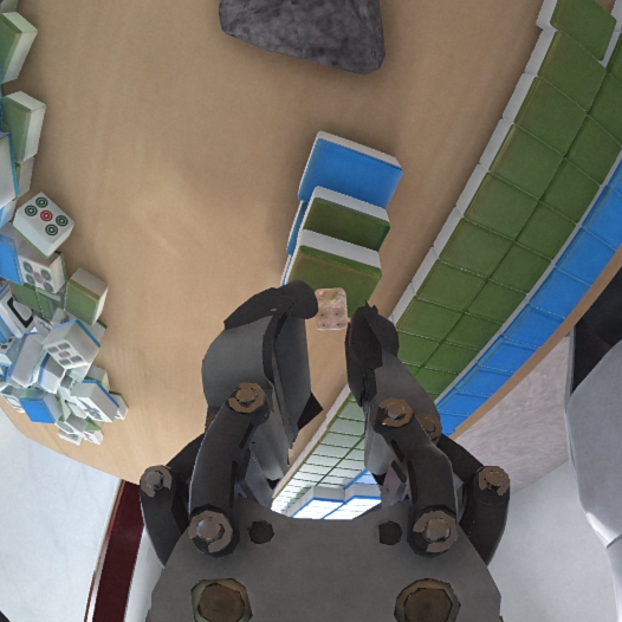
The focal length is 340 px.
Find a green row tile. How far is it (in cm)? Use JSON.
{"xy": [539, 232], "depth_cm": 17.0}
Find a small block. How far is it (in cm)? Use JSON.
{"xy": [326, 306], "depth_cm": 12.0}
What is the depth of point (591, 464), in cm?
24.8
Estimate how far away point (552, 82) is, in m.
0.120
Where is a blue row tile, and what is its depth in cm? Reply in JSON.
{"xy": [603, 219], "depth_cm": 15.9}
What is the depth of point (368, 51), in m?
0.123
